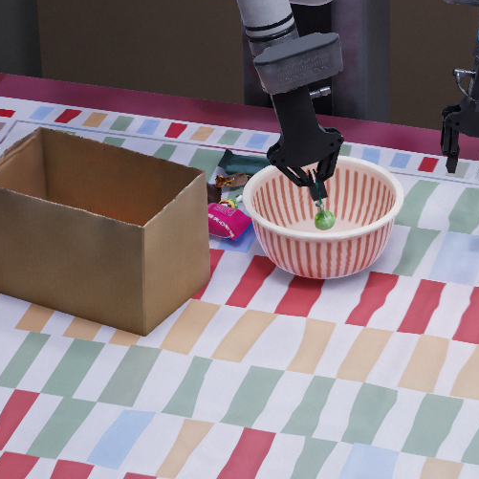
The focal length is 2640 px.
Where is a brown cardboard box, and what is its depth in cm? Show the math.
Pixel: (108, 277)
Endpoints: (68, 314), (114, 145)
Apparent size = √((114 - 68)² + (314 - 145)²) = 175 px
True size ≈ 20.9 cm
Depth = focal length · true size / apparent size = 2640 · 20.9 / 175 = 315.3 cm
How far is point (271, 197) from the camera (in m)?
3.202
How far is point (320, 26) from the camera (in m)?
3.452
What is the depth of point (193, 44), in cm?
436.6
